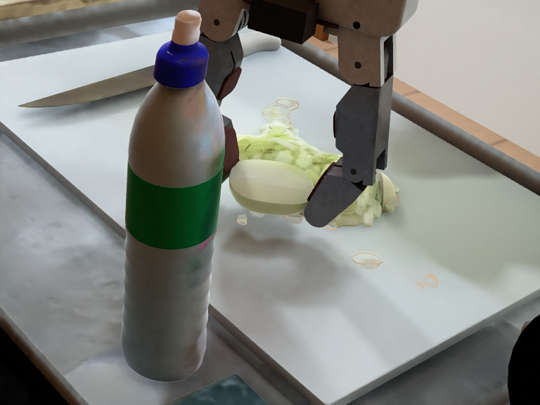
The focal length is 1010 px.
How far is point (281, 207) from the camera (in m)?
0.75
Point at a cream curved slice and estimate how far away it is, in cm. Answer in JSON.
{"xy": [388, 200], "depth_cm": 83.7}
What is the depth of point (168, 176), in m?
0.56
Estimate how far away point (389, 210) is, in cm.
83.7
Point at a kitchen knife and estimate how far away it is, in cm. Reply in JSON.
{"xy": [81, 92], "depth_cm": 92.8}
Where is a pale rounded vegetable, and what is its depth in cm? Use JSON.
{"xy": [261, 179], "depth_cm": 77.8}
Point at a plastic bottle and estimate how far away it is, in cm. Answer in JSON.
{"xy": [165, 202], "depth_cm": 56.9}
